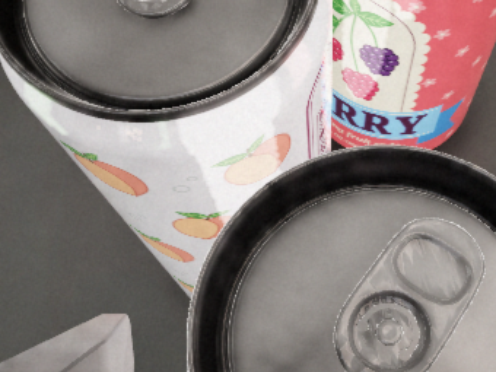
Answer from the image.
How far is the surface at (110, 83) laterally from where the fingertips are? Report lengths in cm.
4.2 cm left
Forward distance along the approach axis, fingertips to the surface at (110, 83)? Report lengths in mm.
around 11 mm
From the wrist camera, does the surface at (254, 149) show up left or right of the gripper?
left
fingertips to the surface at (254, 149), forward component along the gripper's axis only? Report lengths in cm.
around 1.8 cm
